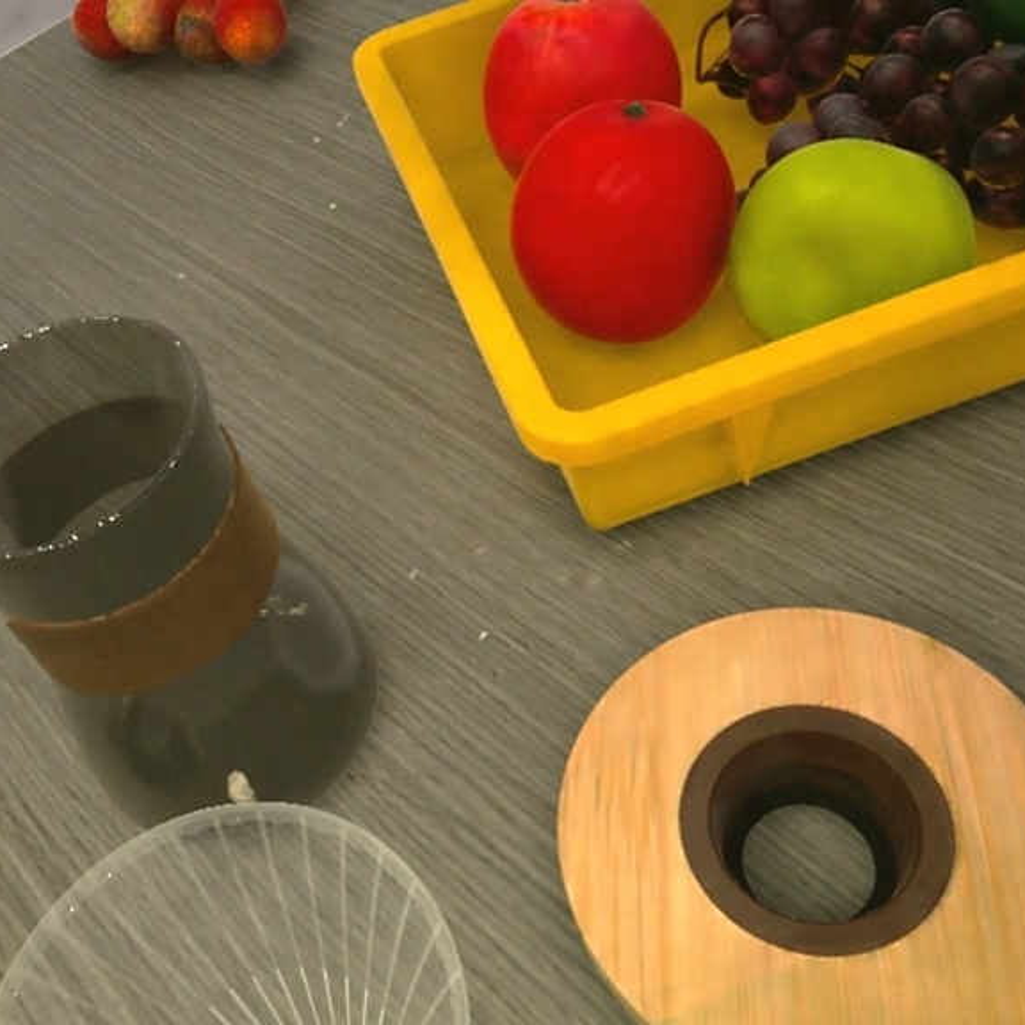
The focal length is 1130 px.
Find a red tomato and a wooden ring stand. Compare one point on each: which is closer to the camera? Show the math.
Red tomato: pixel (661, 235), depth ≈ 36.4 cm
Wooden ring stand: pixel (892, 696), depth ≈ 28.1 cm
Comparison: 28.1 < 36.4
Closer: wooden ring stand
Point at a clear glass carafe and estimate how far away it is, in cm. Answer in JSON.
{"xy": [45, 435], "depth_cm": 28.6}
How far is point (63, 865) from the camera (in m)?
0.329
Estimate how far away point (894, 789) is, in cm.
27.2
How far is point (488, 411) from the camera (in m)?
0.408
